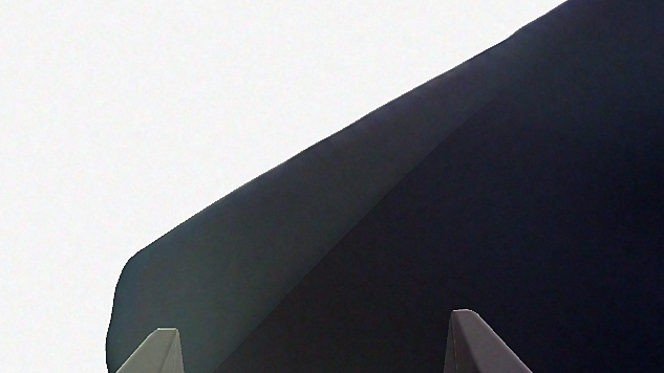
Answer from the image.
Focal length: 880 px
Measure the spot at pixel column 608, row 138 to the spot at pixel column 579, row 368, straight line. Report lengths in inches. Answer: Approx. 2.6 inches
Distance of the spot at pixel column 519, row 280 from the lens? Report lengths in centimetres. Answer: Approx. 21.5 centimetres
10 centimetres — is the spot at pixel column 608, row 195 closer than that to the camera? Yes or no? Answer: No
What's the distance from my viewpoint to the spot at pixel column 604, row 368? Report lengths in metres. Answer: Approx. 0.205 metres
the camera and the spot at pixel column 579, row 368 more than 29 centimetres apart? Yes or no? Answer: No
